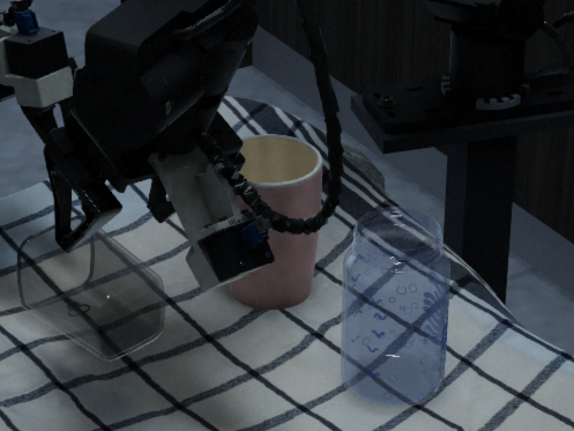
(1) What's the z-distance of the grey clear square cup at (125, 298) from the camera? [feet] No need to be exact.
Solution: roughly 5 ft
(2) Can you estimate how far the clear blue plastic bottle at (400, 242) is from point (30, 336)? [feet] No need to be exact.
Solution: roughly 1 ft
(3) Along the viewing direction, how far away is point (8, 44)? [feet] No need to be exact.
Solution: roughly 4 ft
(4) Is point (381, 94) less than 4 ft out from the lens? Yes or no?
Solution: no
